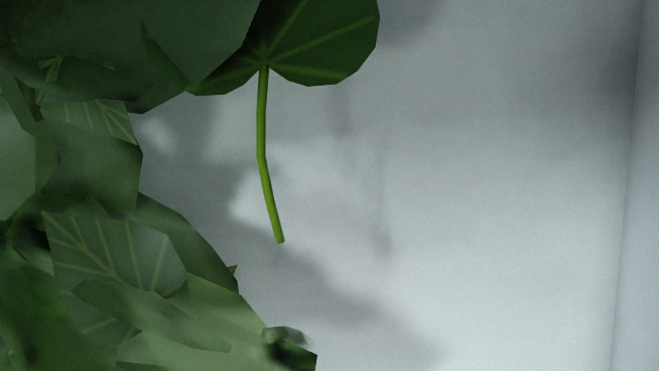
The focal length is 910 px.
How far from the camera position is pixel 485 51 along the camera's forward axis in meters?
0.358

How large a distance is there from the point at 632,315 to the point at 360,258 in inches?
4.33

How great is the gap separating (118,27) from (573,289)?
21.7cm

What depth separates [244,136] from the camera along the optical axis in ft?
1.188

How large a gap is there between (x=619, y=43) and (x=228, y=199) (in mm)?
166

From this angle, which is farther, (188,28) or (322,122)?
(322,122)

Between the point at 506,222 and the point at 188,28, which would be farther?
the point at 506,222

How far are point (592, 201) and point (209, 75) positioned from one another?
0.578ft

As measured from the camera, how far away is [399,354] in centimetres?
38.8

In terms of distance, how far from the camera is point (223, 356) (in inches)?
11.95

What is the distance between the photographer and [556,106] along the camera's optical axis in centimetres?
36.4

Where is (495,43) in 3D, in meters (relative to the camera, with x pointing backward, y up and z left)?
(-0.357, 0.055, -0.065)

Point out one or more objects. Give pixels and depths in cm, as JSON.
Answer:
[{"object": "green leaf", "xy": [333, 34], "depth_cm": 28.2}]

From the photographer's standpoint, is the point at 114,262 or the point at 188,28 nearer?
the point at 188,28

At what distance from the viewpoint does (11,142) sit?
11.47 inches

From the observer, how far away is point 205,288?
287 millimetres

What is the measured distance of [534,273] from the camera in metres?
0.381

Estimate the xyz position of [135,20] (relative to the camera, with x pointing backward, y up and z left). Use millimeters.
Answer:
(-277, 50, 59)
